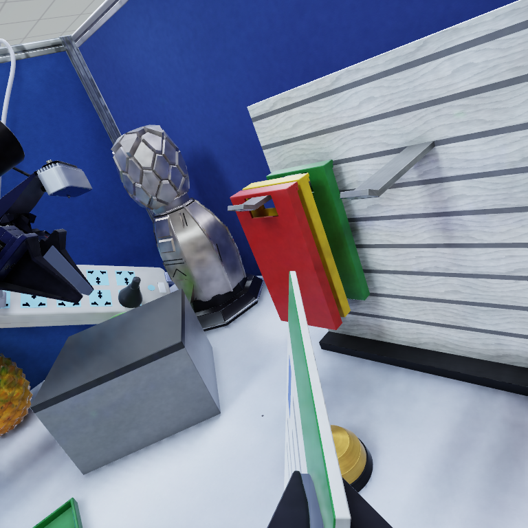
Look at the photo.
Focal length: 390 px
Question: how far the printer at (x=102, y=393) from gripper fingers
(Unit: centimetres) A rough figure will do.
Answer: approx. 34 centimetres

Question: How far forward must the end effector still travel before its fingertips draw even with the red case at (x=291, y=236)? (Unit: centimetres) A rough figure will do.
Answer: approx. 23 centimetres

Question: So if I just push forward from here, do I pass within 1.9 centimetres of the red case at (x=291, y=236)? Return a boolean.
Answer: false

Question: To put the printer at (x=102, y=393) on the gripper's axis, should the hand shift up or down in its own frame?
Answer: down

